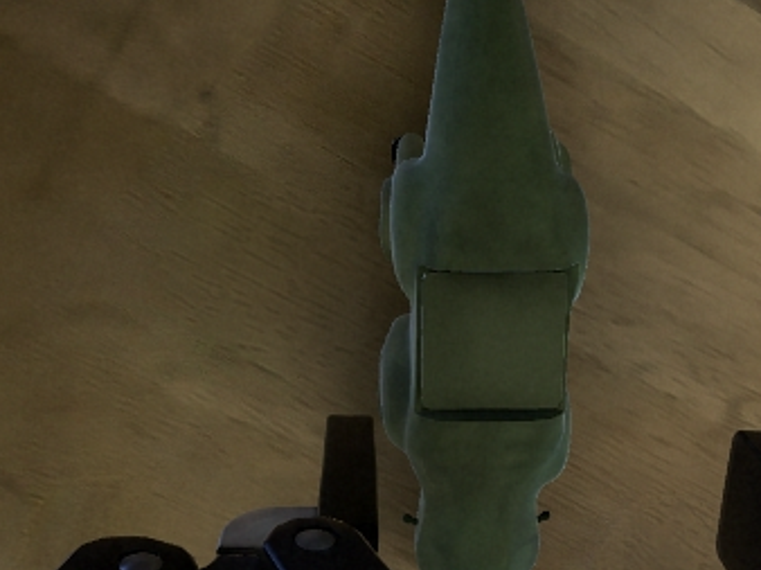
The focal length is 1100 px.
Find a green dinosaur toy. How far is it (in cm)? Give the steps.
Pixel: (523, 208)
Edge pixels: (394, 269), (585, 271)
Size in the image = √((585 - 394)² + (271 - 269)²) = 191 px
Physical size ≈ 4.0 cm
Depth = focal length · physical size / size in the image = 1100 · 4.0 / 191 = 23.0 cm
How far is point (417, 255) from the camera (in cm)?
22.6
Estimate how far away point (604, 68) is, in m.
0.262
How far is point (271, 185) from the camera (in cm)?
27.0
